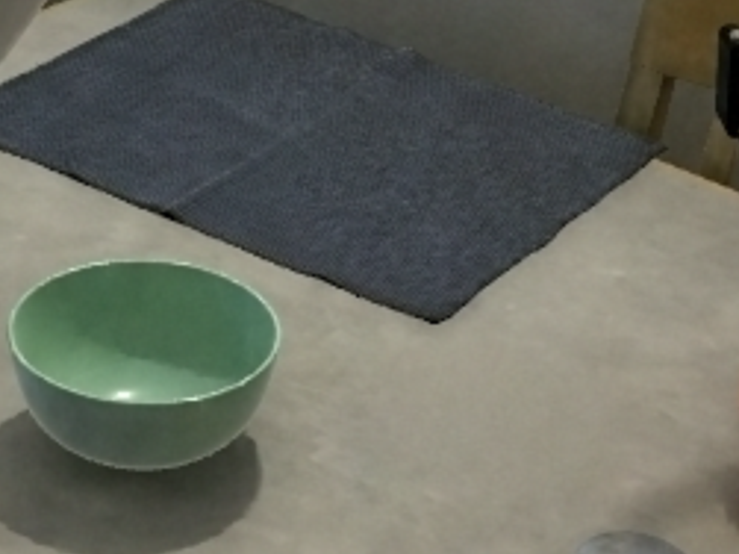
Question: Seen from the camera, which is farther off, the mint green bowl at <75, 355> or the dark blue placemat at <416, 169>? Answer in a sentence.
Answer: That would be the dark blue placemat.

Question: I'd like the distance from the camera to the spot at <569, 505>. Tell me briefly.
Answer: 1.25 metres, roughly.

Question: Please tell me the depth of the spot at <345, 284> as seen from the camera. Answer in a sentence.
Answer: It's roughly 1.44 metres from the lens.

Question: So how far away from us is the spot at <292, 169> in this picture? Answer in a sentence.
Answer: It's roughly 1.56 metres from the lens.

